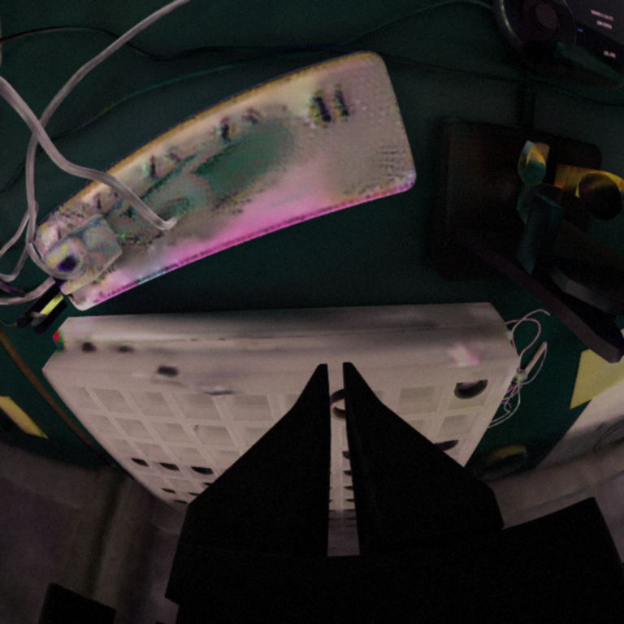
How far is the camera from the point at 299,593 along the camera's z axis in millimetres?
31

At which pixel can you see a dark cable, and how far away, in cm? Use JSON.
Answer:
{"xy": [444, 69], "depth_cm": 12.1}

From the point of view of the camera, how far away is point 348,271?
0.669 ft

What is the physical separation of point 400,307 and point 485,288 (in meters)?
0.067

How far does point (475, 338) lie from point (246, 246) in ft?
0.510

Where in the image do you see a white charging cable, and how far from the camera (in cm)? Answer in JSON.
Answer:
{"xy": [58, 158], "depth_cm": 7.6}

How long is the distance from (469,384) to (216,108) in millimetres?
219

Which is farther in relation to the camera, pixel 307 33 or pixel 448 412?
pixel 448 412

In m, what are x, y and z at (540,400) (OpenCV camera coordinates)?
(0.263, 0.101, 0.292)

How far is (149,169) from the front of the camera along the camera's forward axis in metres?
0.133

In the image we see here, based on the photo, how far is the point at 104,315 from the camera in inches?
9.02

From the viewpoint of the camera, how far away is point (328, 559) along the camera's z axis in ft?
0.111

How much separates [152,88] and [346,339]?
0.620 ft

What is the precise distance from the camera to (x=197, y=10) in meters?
0.108

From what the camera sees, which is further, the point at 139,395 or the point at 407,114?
the point at 139,395

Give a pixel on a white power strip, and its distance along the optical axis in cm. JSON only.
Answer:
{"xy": [253, 179], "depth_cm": 13.8}

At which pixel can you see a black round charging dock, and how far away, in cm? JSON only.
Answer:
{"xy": [521, 24], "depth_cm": 9.1}

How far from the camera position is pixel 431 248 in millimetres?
189

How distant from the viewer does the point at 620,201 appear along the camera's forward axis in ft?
0.272

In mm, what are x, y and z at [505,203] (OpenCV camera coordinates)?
(110, -62, 151)

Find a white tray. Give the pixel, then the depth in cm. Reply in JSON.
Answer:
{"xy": [379, 319], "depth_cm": 20.4}

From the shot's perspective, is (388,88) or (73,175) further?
(73,175)
